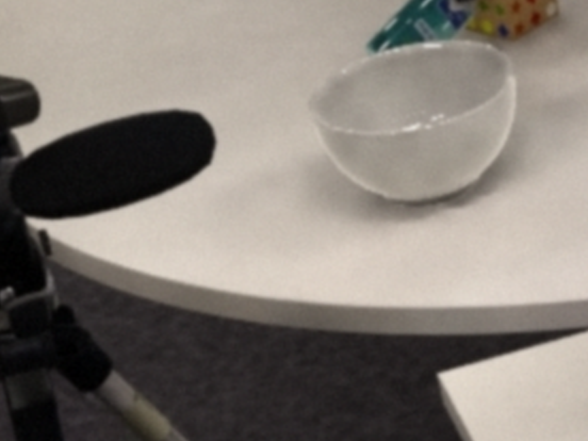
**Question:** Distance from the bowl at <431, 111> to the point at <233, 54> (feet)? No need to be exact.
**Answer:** 1 foot

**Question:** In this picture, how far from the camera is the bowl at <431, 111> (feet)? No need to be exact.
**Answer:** 13 feet

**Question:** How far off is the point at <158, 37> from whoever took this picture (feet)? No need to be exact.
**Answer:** 14 feet

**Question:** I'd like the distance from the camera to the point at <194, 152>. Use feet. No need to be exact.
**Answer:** 11 feet

